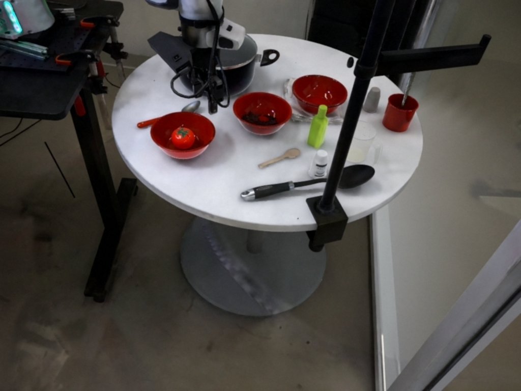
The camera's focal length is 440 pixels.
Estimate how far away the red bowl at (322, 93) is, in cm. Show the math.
Physical size ≈ 16.3 cm
Edge pixels: (292, 89), (347, 92)
Size in pixels = √((347 − 292)² + (92 − 89)²) = 55 px
Distance = focal length × physical size ÷ size in pixels = 440 × 16.3 ÷ 55 = 130.4 cm
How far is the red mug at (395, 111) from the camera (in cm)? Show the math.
Physical size ≈ 7.9 cm
Edge pixels: (385, 109), (413, 116)
Size in pixels = √((413 − 385)² + (116 − 109)²) = 29 px
Distance = focal length × physical size ÷ size in pixels = 440 × 7.9 ÷ 29 = 119.9 cm
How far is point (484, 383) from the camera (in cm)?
154.3
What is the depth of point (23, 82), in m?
1.074
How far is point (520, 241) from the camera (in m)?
0.775
